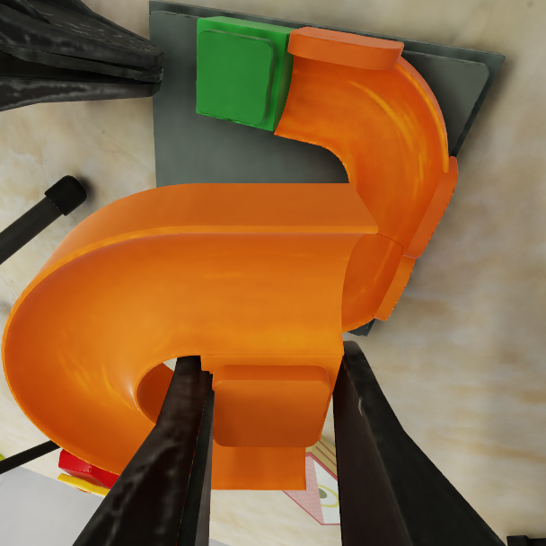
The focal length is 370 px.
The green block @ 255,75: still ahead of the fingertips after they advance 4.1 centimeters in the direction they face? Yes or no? yes
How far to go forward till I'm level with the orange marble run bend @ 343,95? 7.5 centimeters
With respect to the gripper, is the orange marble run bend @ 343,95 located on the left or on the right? right
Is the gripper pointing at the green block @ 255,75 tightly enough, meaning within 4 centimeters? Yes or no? no
